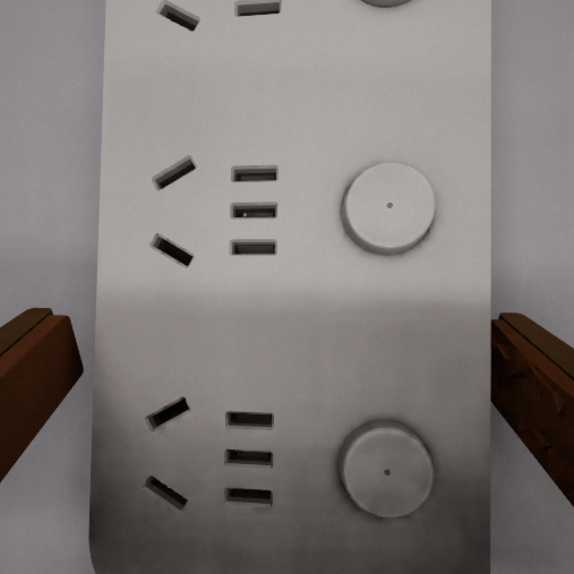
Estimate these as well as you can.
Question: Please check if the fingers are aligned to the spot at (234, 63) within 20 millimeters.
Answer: no

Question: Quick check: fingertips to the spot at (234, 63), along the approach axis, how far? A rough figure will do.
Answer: 0.02 meters

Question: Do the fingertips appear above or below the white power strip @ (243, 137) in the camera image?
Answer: below

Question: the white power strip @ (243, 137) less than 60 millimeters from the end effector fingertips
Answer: yes

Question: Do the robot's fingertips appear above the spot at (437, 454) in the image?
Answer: yes

